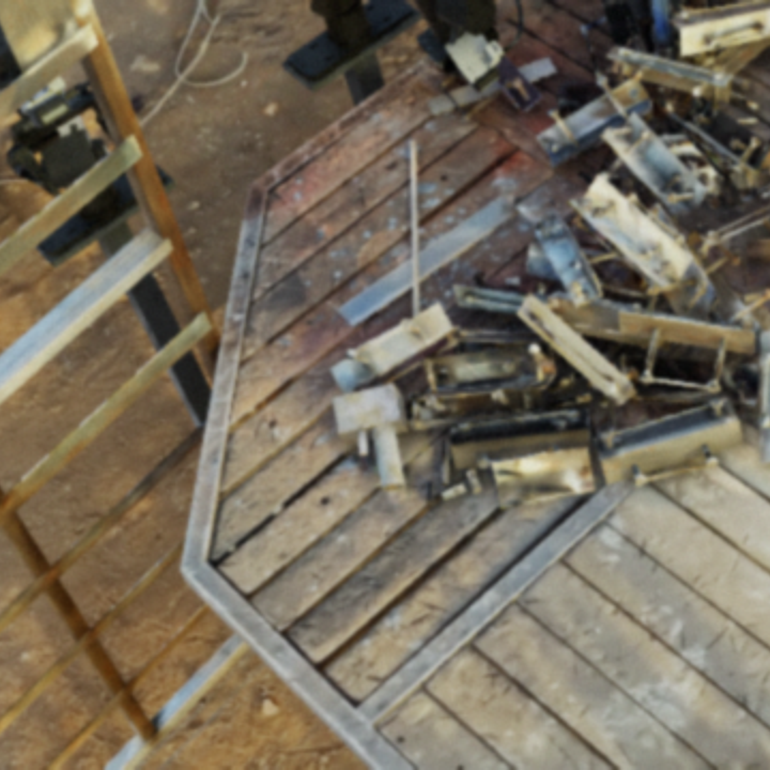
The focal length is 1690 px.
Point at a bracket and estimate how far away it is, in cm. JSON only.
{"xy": [565, 146], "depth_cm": 232.9}
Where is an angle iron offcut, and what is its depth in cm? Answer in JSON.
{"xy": [578, 475], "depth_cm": 200.8}
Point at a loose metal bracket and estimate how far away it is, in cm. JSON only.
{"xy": [704, 127], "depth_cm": 229.7}
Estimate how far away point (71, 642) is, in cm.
282.1
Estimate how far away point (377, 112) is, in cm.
245.7
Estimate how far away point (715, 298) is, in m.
2.07
